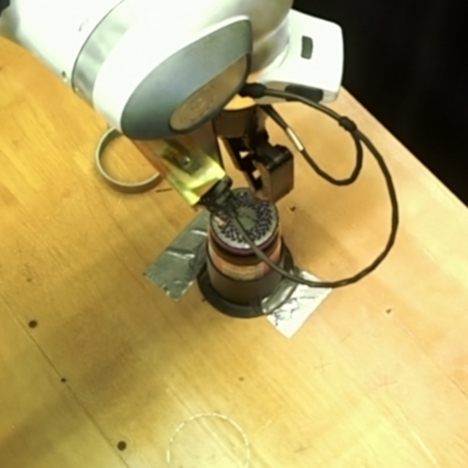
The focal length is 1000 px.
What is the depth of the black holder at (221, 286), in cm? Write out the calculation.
Real size ≈ 7.7 cm
Edge pixels: (201, 268), (264, 299)
Size in the image = √((264 − 201)² + (299 − 268)²) = 70 px
Depth = focal length × real size / size in the image = 1000 × 7.7 / 70 = 110.0 cm
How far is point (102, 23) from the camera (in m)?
0.628
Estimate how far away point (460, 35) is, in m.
1.312
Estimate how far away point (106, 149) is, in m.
1.138
